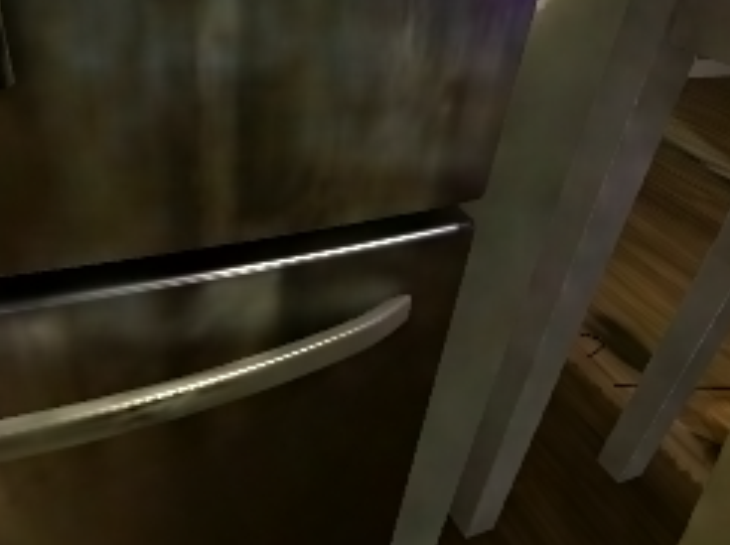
- the spot at pixel [248, 272] z distance from camera: 47.2 cm
- sensor-to-spot at pixel [61, 224] distance: 38.4 cm
- the spot at pixel [1, 147] distance from viewpoint: 34.7 cm
- lens-to-spot at pixel [654, 403] distance: 112.9 cm
- the spot at pixel [618, 275] depth value: 187.0 cm
- depth of the spot at pixel [528, 10]: 47.9 cm
- camera-to-spot at pixel [490, 227] distance: 66.2 cm
